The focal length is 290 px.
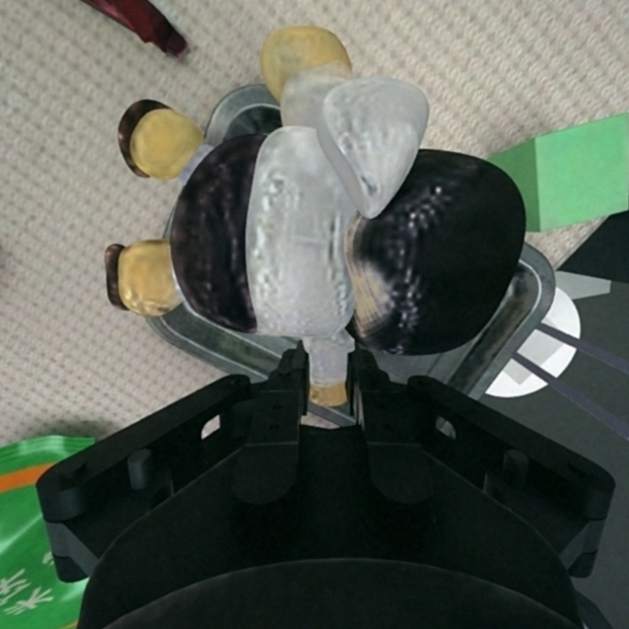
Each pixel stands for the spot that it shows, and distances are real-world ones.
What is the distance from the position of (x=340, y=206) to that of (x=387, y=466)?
0.077 m

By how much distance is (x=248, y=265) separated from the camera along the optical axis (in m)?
0.101

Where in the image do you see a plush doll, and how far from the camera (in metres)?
(351,167), 0.081 metres

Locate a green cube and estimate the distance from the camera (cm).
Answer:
[560,167], 14.5 cm

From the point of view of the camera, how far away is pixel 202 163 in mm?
106

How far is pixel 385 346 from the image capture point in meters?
0.113

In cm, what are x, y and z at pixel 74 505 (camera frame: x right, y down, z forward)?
(-5.1, 4.0, 6.7)

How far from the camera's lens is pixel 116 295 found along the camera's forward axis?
13.8 cm

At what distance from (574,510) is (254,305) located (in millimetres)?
103

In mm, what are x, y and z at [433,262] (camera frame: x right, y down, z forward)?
(37, -17, 89)

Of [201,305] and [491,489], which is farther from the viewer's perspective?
[201,305]

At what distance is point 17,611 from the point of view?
0.803ft

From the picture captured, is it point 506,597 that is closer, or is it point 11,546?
point 506,597

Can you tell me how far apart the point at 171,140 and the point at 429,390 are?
0.139 metres

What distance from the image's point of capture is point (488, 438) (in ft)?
0.265

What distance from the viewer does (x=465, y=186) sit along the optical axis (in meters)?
0.086

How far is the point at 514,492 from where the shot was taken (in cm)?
7.1

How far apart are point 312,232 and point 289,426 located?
0.060 metres

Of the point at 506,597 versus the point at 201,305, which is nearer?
the point at 506,597
